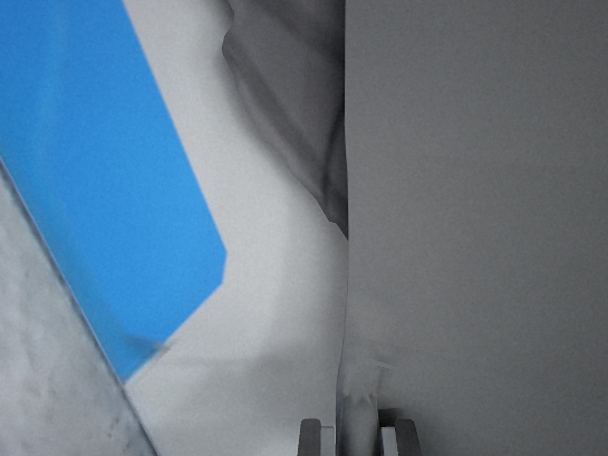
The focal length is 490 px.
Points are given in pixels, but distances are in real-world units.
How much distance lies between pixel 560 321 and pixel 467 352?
20 mm

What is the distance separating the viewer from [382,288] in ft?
0.38

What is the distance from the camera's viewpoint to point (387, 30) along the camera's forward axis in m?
0.10

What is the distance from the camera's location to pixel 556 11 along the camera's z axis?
0.08 metres

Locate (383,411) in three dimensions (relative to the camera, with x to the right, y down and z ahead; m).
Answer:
(0.019, 0.043, 0.115)

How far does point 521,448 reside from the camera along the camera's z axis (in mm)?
101

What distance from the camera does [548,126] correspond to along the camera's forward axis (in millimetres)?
87

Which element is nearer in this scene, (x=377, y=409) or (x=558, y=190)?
(x=558, y=190)

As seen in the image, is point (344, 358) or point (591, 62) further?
point (344, 358)

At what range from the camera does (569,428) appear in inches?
3.77

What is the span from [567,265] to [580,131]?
2.5 centimetres

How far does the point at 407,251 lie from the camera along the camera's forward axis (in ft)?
0.36

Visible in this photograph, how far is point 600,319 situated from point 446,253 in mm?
31

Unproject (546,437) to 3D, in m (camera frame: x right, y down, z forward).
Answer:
(0.050, 0.043, 0.099)

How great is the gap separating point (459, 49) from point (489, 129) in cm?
1.6

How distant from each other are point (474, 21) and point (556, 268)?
1.92 inches

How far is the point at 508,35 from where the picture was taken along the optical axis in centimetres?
8.9

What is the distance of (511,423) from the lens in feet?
0.34

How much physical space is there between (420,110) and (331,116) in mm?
35

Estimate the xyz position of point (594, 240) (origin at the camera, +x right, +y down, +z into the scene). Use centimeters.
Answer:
(5.2, 0.2, 8.7)
